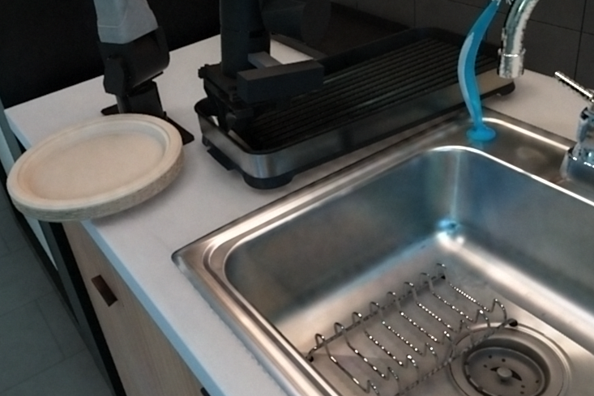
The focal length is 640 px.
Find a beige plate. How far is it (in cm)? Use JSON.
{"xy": [85, 176], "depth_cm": 80.4}
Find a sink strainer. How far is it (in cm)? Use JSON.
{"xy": [493, 367], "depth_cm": 69.0}
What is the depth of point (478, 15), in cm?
96.2
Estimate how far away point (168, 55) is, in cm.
88.1
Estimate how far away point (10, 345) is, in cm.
183.0
